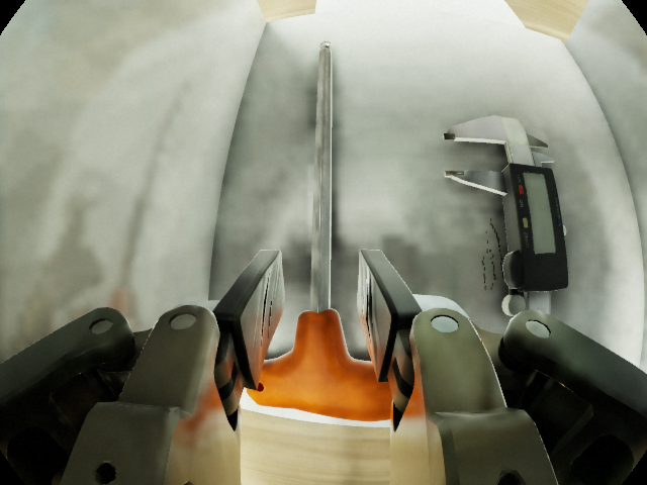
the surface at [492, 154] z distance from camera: 4.7 inches
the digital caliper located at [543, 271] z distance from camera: 3.6 inches
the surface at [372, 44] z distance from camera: 5.9 inches
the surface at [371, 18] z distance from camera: 6.2 inches
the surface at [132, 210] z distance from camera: 3.2 inches
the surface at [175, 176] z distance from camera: 4.1 inches
